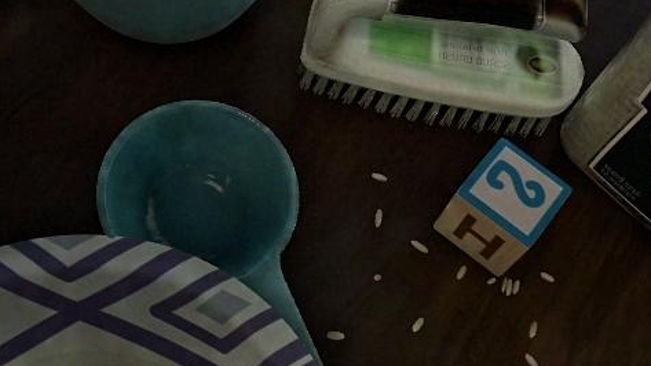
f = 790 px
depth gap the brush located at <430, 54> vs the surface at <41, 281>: 6.3 centimeters
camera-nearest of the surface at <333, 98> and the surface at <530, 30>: the surface at <530, 30>
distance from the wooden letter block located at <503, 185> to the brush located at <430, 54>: 5.8 centimeters
